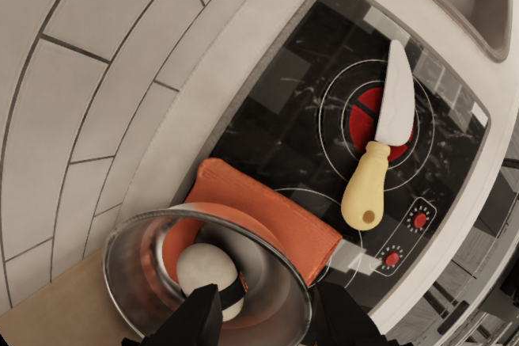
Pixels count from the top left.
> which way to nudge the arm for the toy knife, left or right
right
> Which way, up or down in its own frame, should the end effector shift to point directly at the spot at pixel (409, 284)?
down
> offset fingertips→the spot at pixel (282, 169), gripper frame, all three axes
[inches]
right 0.3 inches / up 2.1 inches / forward 2.4 inches
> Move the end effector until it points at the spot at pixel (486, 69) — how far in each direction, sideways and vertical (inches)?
right 8.1 inches / up 5.6 inches
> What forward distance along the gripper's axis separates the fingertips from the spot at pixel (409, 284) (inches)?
about 2.6 inches
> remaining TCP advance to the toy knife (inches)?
about 2.2 inches
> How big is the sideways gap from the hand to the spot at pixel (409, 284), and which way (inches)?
right 4.9 inches
